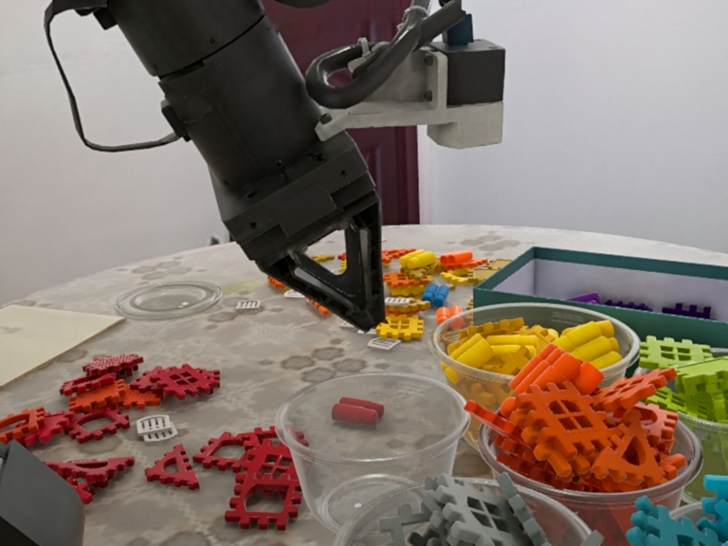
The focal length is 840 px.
The clear round lid at pixel x=199, y=297 is at a depth of 44.9 in.
Of point x=241, y=251 and the red arch panel at pixel x=96, y=435, the one farther from the camera is point x=241, y=251.
The camera depth at point x=247, y=297 is 44.8 in.
From where the picture was taken, the red gable at pixel x=177, y=452 is about 28.5 in away.
Between the cream rectangular slab at pixel x=24, y=332 and point x=22, y=414, the one more in the foreground is point x=22, y=414.
The distance between the lens and point x=315, y=310 is 42.3 in.
